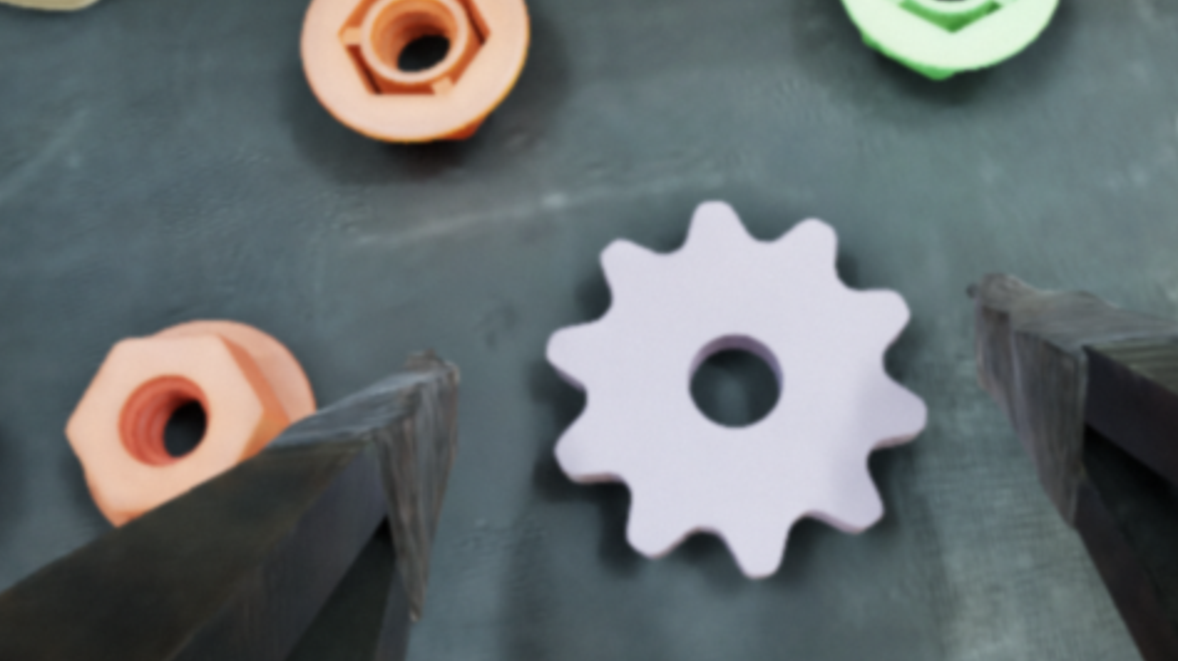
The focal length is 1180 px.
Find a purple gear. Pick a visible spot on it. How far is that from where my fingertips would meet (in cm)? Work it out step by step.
Where the fingertips would meet: pixel (715, 340), depth ~ 15.0 cm
Purple gear: pixel (838, 411), depth ~ 16.4 cm
Ahead = object depth - fingertip depth = 16.4 - 15.0 = 1.4 cm
Right of the fingertips ~ 1.7 cm
Down from the fingertips ~ 1.1 cm
Distance = sqrt(ahead**2 + right**2 + down**2) = sqrt(1.4**2 + 1.7**2 + 1.1**2) = 2.5 cm
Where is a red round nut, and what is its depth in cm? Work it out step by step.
Pixel: (493, 28)
Edge pixels: (300, 38), (528, 38)
Size in pixels = 528 - 300 = 228 px
Physical size ~ 3.4 cm
Depth = focal length * physical size / size in pixels = 1180 * 3.4 / 228 = 17.6 cm
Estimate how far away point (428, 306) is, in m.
0.180
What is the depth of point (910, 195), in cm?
18.3
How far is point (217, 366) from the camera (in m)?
0.163
